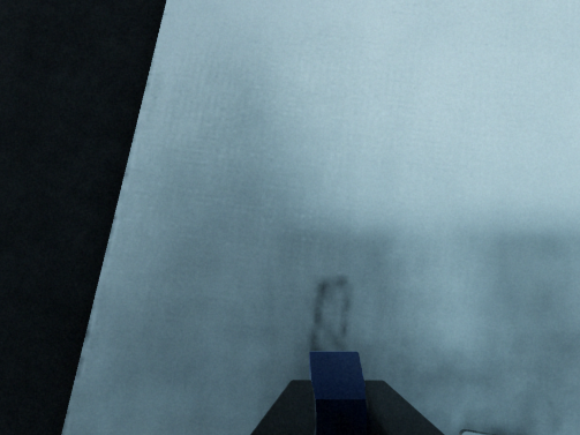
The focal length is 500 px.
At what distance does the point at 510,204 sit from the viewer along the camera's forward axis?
5.04 inches

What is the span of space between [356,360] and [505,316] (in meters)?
0.05

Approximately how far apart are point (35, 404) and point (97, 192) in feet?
0.18

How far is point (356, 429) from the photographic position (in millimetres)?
80

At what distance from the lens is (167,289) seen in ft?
0.41

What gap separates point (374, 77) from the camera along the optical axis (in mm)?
134

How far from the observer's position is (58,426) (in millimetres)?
127

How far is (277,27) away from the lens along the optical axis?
0.14 metres

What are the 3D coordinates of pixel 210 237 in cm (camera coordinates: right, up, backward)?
(-2.0, -0.5, -12.8)

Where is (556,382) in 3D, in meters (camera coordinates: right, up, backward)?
(0.064, -0.040, -0.121)

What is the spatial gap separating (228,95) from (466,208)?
0.228 ft

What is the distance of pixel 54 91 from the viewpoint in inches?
5.56

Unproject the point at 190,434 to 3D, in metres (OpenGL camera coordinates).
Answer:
(-0.023, -0.051, -0.121)

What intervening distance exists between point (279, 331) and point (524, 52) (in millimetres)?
100

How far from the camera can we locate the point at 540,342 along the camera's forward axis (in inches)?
4.82

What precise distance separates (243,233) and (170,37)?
0.06 metres

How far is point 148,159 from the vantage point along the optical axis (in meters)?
0.13

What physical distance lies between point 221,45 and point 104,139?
0.137 ft
